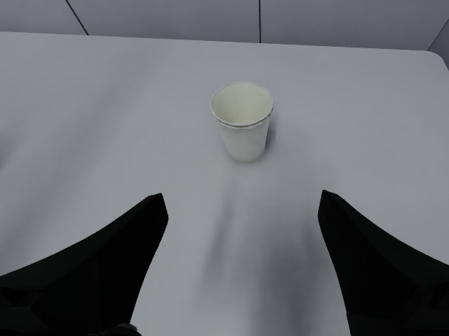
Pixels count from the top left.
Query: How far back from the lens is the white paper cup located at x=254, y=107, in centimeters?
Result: The white paper cup located at x=254, y=107 sits about 29.0 centimeters away.
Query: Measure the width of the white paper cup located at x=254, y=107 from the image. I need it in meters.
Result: The white paper cup located at x=254, y=107: about 0.066 meters.
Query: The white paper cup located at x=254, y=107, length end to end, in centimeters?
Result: 9.9 centimeters end to end.
